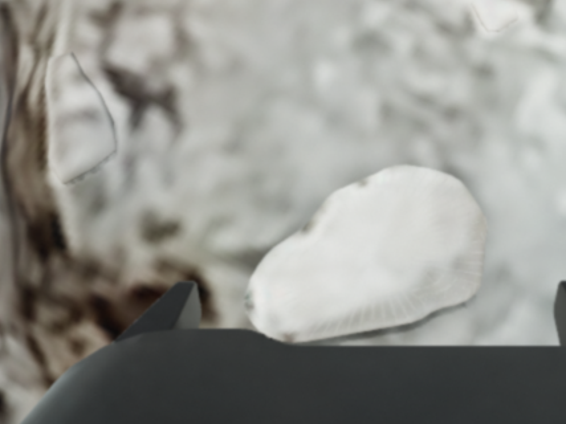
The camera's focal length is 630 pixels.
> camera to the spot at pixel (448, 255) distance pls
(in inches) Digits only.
7.5
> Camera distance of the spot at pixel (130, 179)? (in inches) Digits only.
7.9
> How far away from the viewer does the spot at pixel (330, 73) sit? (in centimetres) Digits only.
21.5
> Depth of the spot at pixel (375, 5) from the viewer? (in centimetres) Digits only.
21.6
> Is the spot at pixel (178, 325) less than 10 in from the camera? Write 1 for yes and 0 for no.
1
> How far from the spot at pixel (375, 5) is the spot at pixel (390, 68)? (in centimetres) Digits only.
2.3
